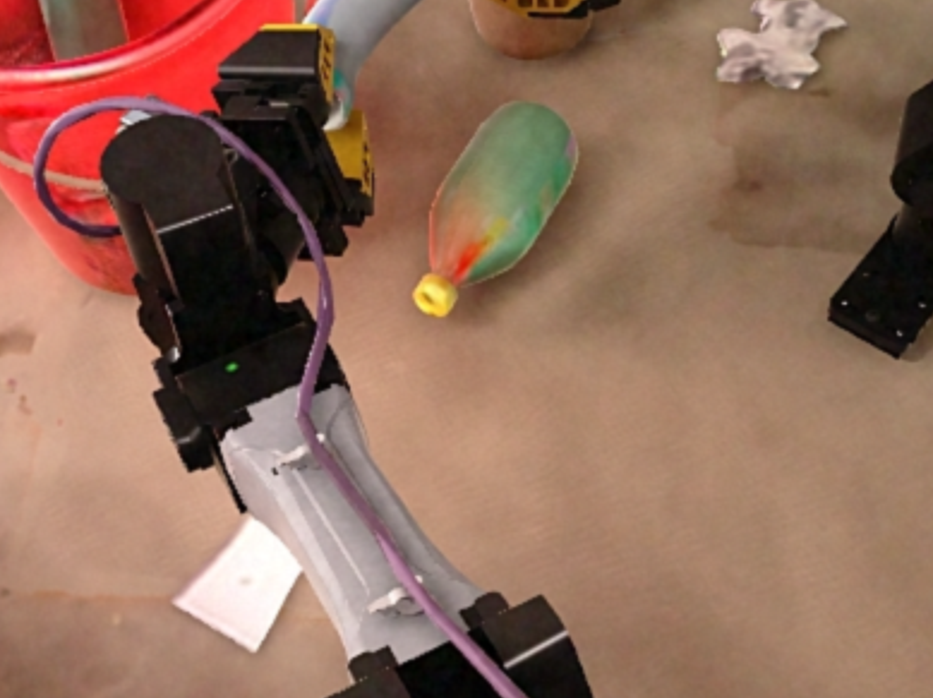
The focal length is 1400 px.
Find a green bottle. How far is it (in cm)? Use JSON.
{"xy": [521, 147], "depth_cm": 108.9}
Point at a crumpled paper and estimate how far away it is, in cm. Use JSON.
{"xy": [780, 41], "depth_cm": 123.2}
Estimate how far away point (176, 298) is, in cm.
66.5
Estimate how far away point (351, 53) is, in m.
0.78
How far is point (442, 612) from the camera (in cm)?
50.4
